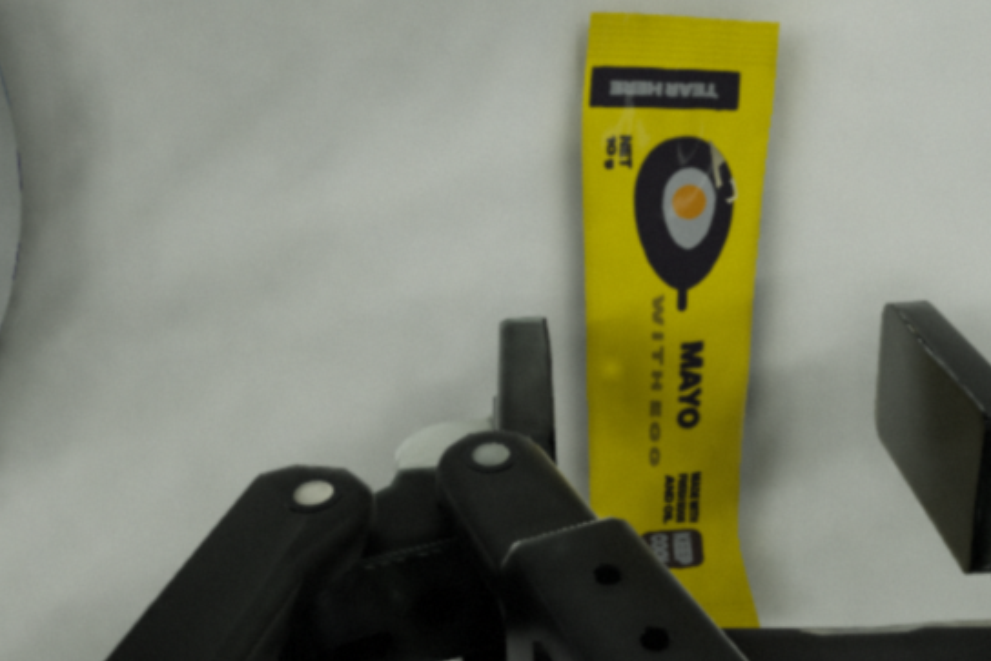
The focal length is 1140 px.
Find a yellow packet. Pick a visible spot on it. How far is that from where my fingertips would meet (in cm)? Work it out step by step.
Where the fingertips would meet: at (706, 367), depth ≈ 17.3 cm
Yellow packet: at (705, 188), depth ≈ 17.3 cm
Ahead = object depth - fingertip depth = 17.3 - 17.3 = 0.0 cm
Right of the fingertips ≈ 0.0 cm
Down from the fingertips ≈ -2.7 cm
Total distance = √(ahead² + right² + down²) = √(0.0² + 0.0² + (-2.7)²) = 2.7 cm
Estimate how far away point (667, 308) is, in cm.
17.8
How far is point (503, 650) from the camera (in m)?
0.13
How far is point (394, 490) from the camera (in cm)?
12.8
